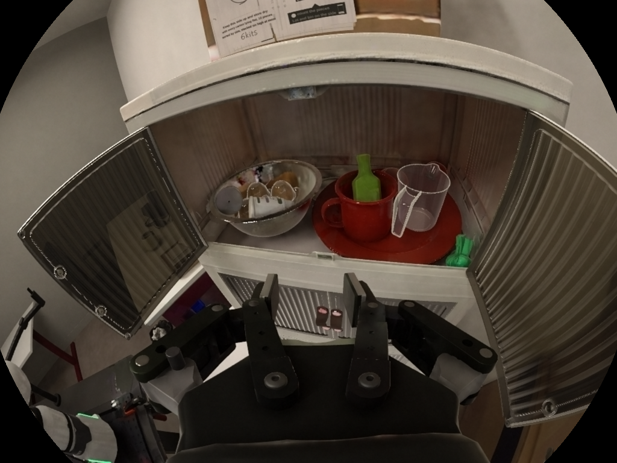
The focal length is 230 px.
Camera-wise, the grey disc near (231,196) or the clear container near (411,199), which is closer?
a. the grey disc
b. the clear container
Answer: b
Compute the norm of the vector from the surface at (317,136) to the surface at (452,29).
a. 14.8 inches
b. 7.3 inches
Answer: a
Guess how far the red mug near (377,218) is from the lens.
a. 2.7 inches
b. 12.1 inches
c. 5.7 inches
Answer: b
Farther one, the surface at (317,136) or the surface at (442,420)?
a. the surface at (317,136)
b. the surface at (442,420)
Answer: a
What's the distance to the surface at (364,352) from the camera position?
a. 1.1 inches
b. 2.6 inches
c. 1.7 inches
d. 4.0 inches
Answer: b
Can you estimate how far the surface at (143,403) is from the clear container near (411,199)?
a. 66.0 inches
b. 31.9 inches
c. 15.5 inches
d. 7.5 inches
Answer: b
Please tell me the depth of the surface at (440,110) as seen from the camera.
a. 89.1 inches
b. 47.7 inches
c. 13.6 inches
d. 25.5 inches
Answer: c
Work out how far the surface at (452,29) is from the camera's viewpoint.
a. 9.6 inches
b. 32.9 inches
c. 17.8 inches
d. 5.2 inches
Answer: a
